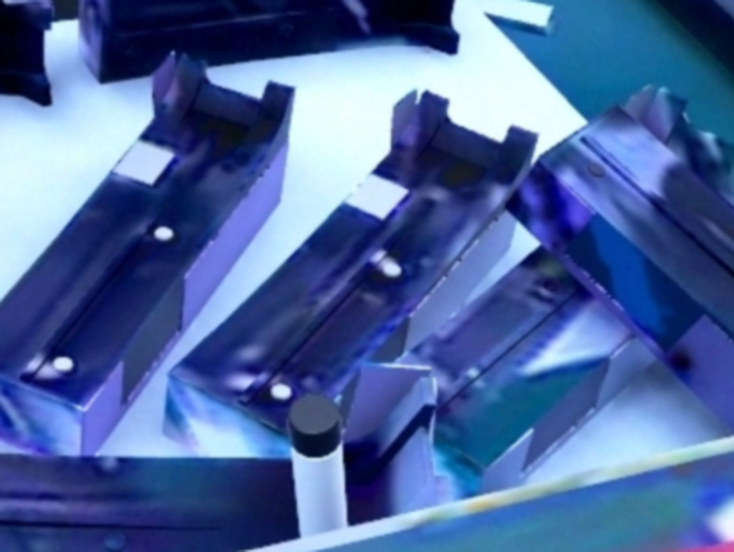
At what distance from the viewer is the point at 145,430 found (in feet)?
1.43

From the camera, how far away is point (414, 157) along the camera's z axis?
510 mm

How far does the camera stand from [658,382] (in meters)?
0.49

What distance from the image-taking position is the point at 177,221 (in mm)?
470

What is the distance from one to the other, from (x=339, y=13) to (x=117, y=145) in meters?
0.12

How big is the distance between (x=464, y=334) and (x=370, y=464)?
0.271ft

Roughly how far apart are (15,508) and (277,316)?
10.9cm

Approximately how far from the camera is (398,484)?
1.218 feet

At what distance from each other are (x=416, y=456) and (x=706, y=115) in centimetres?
31.8

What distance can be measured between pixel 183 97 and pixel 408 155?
0.08 meters

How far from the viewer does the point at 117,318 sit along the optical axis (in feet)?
1.42

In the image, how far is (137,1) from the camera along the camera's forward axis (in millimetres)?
565

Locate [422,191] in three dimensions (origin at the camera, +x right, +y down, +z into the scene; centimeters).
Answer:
(1.8, -2.8, 49.8)

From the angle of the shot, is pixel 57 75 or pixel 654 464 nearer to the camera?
pixel 654 464

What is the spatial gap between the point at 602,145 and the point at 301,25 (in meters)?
0.19

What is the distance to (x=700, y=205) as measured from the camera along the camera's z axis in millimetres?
464

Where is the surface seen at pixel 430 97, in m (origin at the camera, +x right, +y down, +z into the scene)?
(0.022, -0.062, 0.516)

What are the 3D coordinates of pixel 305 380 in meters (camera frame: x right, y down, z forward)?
(-0.018, 0.030, 0.425)

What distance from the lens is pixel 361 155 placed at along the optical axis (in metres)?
0.57
